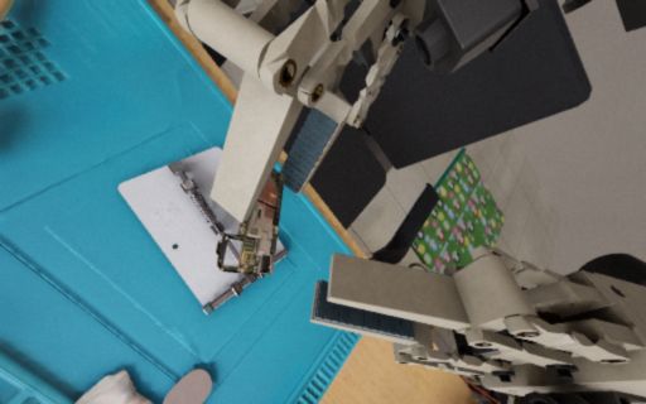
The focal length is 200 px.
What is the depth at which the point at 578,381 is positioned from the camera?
86 mm

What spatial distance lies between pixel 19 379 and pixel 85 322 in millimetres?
34

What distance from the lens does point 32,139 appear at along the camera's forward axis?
136 millimetres

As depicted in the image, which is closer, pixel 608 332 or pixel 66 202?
pixel 608 332

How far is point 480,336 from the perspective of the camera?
7.6 cm

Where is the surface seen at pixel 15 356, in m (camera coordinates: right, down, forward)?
(-0.188, 0.095, 0.122)

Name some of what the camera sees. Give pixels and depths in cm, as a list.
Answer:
- phone motherboard (259, 240): 11.0 cm

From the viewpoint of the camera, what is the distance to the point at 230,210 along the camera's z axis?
9.1 centimetres

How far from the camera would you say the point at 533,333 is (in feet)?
0.21

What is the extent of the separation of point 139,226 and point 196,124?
98 millimetres

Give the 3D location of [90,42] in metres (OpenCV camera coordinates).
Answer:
(-0.183, -0.126, 0.156)

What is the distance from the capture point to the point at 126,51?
16.6 centimetres

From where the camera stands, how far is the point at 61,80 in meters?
0.15

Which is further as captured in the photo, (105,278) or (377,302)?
(105,278)

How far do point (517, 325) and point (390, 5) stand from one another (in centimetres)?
11.3

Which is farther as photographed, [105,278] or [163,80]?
[163,80]

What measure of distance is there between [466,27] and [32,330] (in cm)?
27.4

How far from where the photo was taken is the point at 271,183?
12.2 cm
